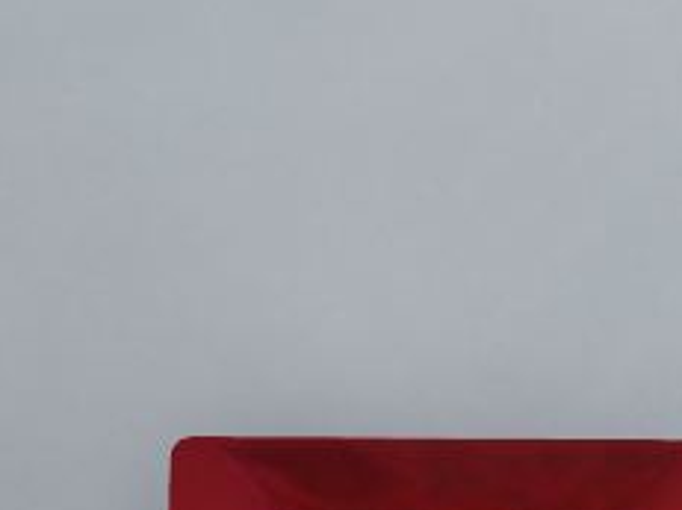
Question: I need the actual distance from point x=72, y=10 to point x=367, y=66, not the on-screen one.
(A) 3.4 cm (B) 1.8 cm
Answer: (A)

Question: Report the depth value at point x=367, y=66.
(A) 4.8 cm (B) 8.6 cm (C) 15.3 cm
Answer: (C)

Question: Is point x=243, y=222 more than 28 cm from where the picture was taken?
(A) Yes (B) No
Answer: (B)

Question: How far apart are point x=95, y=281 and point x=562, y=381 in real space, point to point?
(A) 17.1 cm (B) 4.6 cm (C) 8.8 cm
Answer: (B)

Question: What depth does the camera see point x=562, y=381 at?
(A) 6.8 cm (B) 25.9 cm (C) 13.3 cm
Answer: (C)

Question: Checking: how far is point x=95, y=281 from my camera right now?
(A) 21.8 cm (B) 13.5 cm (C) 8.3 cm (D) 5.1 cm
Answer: (B)

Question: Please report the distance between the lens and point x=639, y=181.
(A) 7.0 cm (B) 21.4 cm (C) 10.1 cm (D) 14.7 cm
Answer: (D)

